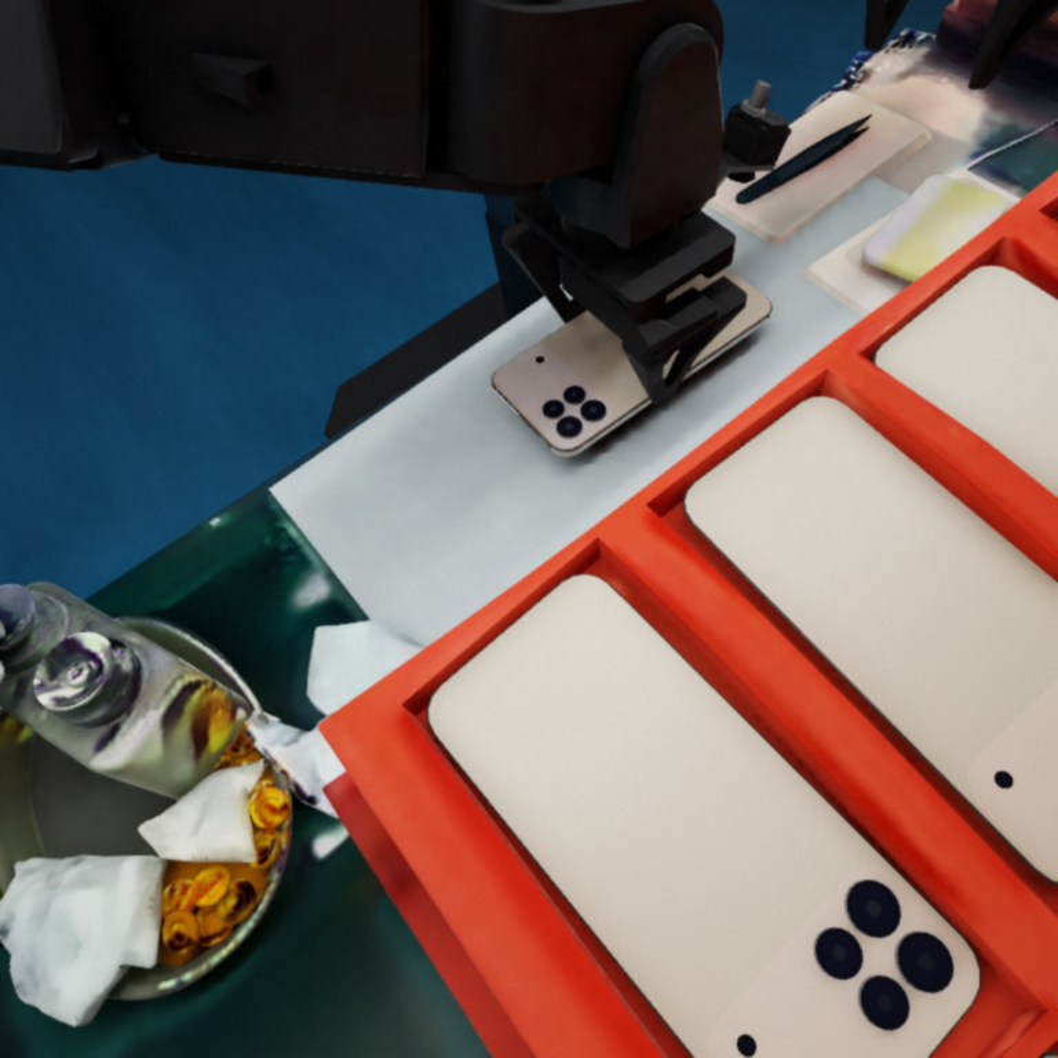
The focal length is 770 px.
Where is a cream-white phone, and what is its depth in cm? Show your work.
Location: (748, 849)
Opposite edges: (605, 950), (791, 764)
Size in the image = sqrt((791 - 605)**2 + (950 - 764)**2) = 263 px
True size ~ 7.8 cm
Depth = focal length * true size / size in the image = 770 * 7.8 / 263 = 22.8 cm
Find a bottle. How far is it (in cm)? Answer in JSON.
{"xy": [97, 689], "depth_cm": 31.5}
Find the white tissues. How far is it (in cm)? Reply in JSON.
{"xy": [50, 919], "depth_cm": 33.5}
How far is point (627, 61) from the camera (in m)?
0.28
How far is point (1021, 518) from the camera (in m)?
0.26
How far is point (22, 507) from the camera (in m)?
1.46
